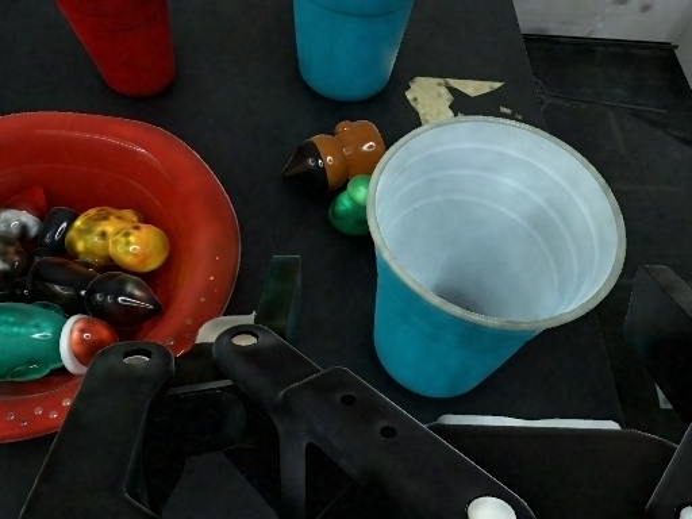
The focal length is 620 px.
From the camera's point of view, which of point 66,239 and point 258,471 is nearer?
point 258,471

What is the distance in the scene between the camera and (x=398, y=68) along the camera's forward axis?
1.441 feet

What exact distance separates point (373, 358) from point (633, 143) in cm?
134.8

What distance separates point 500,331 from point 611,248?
0.183 ft

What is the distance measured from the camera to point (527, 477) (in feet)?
0.29

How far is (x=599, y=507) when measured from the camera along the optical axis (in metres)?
0.08

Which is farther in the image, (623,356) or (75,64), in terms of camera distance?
(623,356)

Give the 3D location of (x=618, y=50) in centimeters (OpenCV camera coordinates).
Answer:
(72.0, -55.2, 162.8)

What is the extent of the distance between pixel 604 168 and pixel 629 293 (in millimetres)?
327

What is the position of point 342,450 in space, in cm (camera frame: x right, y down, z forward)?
(0.0, 2.7, 8.6)

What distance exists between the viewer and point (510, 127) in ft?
0.83

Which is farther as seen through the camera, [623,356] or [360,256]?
[623,356]

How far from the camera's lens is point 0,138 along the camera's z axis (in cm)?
31.5

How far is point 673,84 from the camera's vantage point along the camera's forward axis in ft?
5.17

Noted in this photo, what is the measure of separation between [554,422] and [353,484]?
3.6 centimetres

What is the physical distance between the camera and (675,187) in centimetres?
138.8

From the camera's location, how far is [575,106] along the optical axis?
59.03 inches
